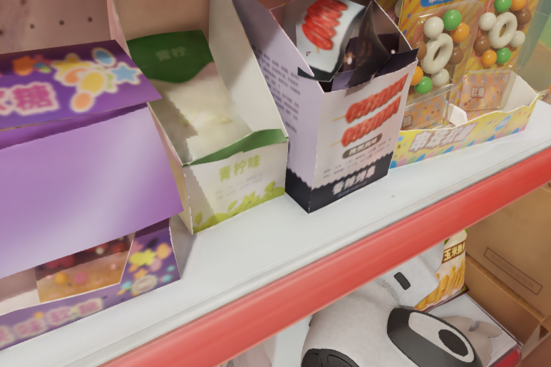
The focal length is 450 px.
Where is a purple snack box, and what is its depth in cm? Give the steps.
Pixel: (120, 170)
Endpoints: (24, 51), (59, 327)
Size in the image = sqrt((59 - 24)^2 + (327 - 51)^2) = 278 px
Actual size ≈ 16.9 cm
Distance = focal length * actual size / size in the image = 450 * 16.9 / 278 = 27.4 cm
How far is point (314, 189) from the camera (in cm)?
37.2
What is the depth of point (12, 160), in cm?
24.9
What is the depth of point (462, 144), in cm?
47.4
